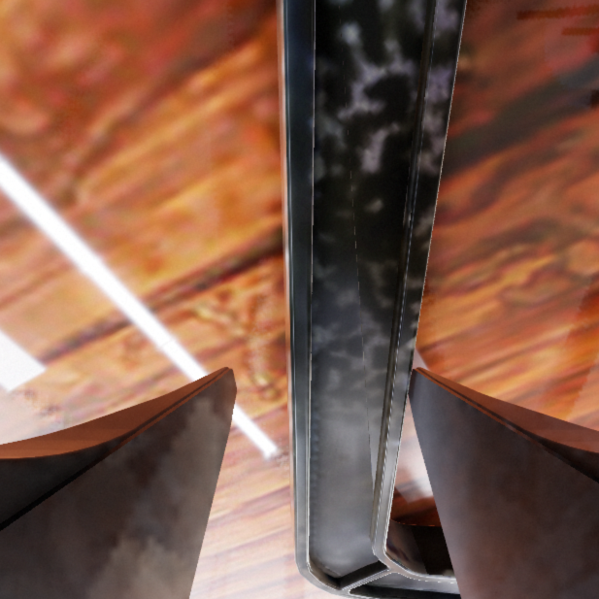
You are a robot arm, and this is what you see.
<question>I need the actual distance from the point at <156, 217> to the point at <16, 28>, not the on-screen one.</question>
<answer>A string stretched from the point at <156, 217> to the point at <16, 28> would measure 0.051 m.</answer>
<question>I wonder if the point at <493, 347> is further away from the camera than the point at <527, 433>. True or false?</question>
<answer>True.</answer>
<question>What distance is the point at <93, 190> from the camera at?</question>
<answer>The depth of the point at <93, 190> is 0.114 m.</answer>
